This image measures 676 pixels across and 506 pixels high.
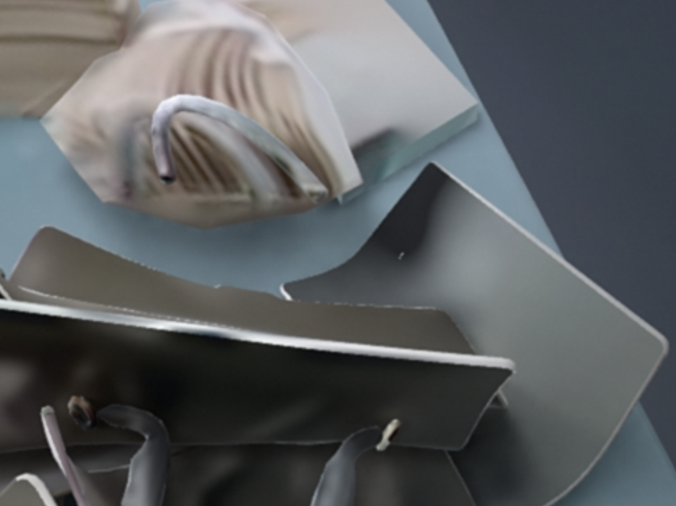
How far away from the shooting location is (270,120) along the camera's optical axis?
0.768 metres

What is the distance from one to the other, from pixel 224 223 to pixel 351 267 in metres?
0.109

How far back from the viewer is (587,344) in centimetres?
55.1

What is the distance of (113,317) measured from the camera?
0.415 meters

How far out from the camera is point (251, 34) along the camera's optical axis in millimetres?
940

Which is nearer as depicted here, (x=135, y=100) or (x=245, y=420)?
(x=245, y=420)

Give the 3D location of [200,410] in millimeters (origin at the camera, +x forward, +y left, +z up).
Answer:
(451, 65, -75)

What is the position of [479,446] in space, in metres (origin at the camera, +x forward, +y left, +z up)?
(0.571, -0.086, -0.118)

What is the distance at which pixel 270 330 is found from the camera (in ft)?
1.871

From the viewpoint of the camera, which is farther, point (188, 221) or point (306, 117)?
point (306, 117)

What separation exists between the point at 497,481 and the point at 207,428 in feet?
0.617

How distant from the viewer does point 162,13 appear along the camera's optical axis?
0.999m

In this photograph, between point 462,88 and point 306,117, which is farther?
point 462,88

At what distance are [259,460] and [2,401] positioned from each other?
133 millimetres

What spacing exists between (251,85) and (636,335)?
429mm

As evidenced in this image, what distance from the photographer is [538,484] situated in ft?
1.791

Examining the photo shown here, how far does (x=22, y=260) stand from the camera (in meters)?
0.560
